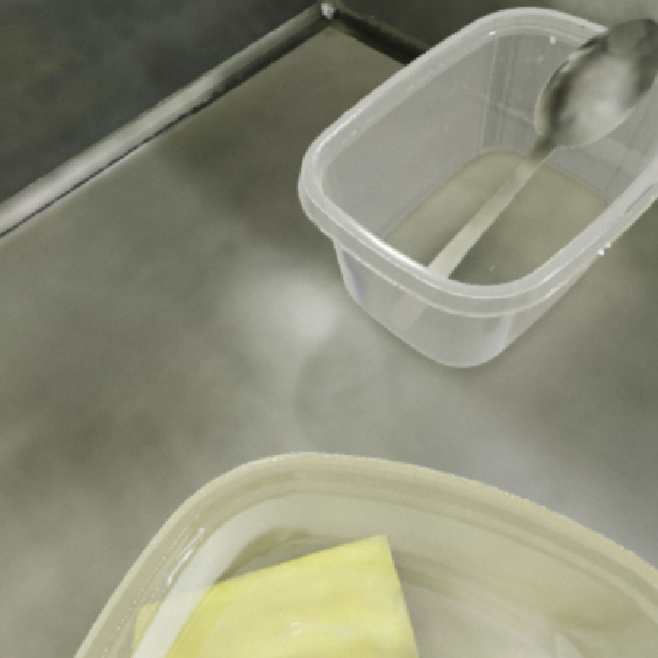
Is the spot at pixel x=232, y=261 at a shallower depth than the spot at pixel x=120, y=432? Format: JSON
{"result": false}
Is the spot at pixel x=331, y=420 at a shallower depth than the spot at pixel x=79, y=130? Format: JSON
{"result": true}
Is the spot at pixel x=108, y=250 at a shallower depth than the spot at pixel x=143, y=409? Format: JSON
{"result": false}
Is the spot at pixel x=416, y=5 at a shallower depth than the clear plastic container at x=412, y=130? Format: JSON
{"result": false}
What is the distance between the camera and the steel spoon at x=571, y=105 in cm? Format: JSON
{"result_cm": 24.6}
